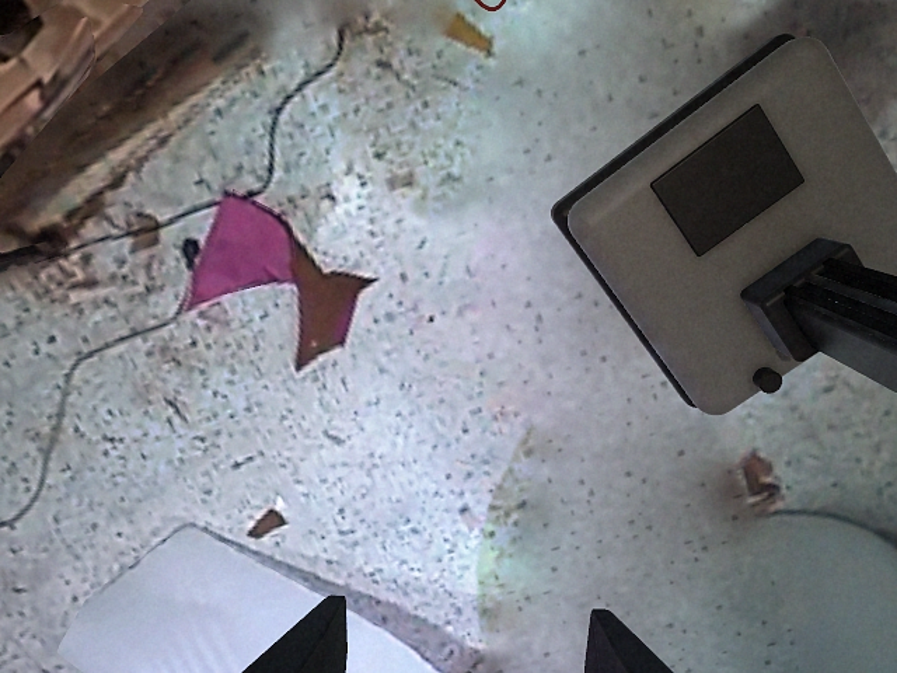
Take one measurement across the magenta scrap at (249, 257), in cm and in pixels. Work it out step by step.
True size ≈ 17.0 cm
Edges: (213, 245), (298, 275)
Size in the image = sqrt((298 - 213)^2 + (275 - 245)^2) = 90 px
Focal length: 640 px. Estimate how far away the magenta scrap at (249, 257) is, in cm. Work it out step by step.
Depth = focal length * true size / size in the image = 640 * 17.0 / 90 = 120.9 cm
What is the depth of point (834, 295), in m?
0.913
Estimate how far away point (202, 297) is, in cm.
125.9
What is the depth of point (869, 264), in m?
1.063
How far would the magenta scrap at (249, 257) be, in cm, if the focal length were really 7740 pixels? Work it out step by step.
Depth = focal length * true size / size in the image = 7740 * 17.0 / 90 = 1462.0 cm
